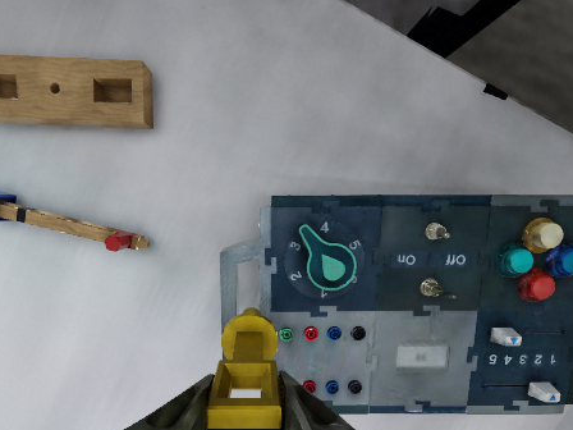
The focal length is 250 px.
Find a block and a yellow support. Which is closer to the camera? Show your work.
Block: at (125, 94), depth ≈ 29.0 cm
Yellow support: at (235, 420), depth ≈ 11.9 cm
Depths: 11.9 < 29.0
Closer: yellow support
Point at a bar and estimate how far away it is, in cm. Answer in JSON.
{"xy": [51, 218], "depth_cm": 28.9}
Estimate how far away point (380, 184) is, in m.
0.312
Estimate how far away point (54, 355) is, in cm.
33.7
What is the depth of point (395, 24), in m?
0.501
